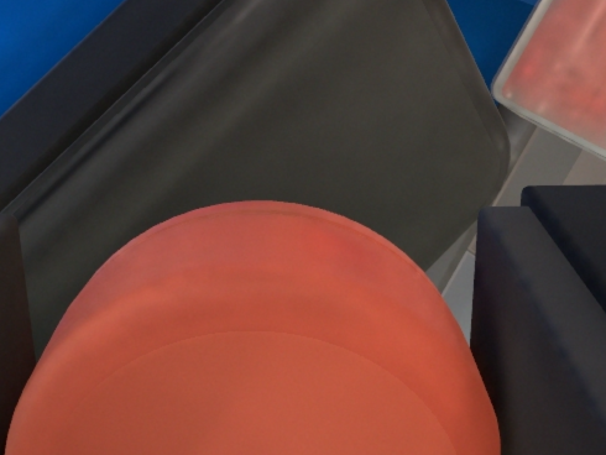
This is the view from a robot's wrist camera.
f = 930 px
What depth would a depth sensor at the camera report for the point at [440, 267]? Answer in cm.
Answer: 36 centimetres
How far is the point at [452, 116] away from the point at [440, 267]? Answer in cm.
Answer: 12 centimetres
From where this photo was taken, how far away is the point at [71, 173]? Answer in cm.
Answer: 21 centimetres
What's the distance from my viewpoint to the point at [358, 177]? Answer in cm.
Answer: 24 centimetres
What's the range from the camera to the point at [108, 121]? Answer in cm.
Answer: 22 centimetres
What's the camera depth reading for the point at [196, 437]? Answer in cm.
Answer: 5 centimetres
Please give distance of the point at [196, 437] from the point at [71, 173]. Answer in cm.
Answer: 17 centimetres
